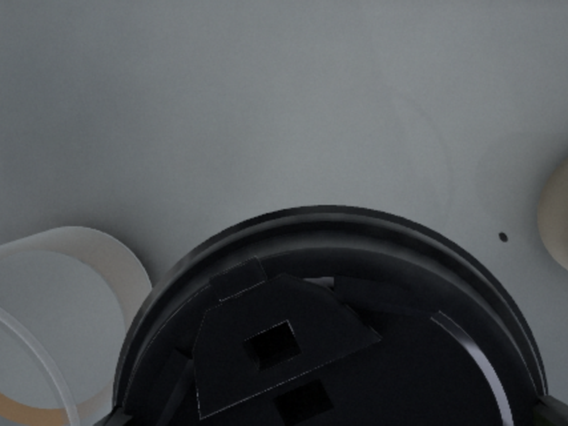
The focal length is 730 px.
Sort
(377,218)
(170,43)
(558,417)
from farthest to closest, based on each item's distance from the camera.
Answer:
(170,43) → (377,218) → (558,417)

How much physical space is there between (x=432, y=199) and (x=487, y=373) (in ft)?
0.578

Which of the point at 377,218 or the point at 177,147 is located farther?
the point at 177,147

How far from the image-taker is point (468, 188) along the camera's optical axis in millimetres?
305

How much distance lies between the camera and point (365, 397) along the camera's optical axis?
138mm

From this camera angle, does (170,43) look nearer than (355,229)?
No

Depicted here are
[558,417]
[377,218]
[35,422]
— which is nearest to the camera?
[558,417]

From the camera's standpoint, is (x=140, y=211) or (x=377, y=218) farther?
(x=140, y=211)

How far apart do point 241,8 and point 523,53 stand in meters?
0.115

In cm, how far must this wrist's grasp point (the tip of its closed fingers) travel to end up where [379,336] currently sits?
1.7

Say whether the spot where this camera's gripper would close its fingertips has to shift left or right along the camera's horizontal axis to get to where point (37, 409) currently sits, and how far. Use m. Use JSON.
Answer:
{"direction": "left", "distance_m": 0.103}

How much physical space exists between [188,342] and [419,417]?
46mm

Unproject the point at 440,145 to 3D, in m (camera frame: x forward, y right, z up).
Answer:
(0.303, 0.065, 0.028)

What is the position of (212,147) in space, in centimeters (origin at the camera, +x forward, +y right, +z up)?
(30.8, -3.0, 2.8)

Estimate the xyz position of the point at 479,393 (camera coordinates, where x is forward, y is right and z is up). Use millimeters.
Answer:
(137, 36, -34)

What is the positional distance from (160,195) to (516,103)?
6.01 inches

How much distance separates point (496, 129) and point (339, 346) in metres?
0.192

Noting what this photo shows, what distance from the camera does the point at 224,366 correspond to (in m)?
0.136

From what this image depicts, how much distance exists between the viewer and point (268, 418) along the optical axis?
139 millimetres

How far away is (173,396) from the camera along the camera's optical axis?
0.451ft

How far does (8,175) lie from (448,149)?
18.8 cm

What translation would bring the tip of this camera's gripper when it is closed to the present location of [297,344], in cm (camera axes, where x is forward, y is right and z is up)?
(0.1, -0.5, 1.0)

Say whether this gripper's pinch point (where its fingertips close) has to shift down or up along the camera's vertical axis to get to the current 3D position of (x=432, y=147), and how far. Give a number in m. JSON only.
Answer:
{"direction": "up", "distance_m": 0.063}

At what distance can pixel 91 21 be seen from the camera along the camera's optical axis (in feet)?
0.990

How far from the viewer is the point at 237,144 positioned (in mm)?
307

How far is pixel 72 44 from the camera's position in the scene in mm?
304

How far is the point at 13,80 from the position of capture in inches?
12.10
